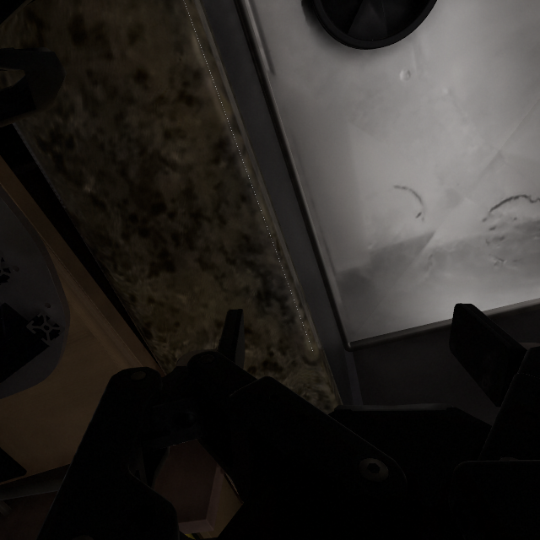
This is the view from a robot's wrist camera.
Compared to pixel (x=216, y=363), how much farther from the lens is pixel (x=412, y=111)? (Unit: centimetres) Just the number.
18.3

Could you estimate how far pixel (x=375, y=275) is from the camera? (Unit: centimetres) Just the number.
36.0

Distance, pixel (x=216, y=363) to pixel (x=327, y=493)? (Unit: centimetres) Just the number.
4.8

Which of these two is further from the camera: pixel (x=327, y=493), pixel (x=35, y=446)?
pixel (x=35, y=446)

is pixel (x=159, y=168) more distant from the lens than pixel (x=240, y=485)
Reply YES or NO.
YES

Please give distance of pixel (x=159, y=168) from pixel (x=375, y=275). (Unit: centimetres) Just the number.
24.7

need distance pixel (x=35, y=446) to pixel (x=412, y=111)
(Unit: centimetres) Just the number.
52.4

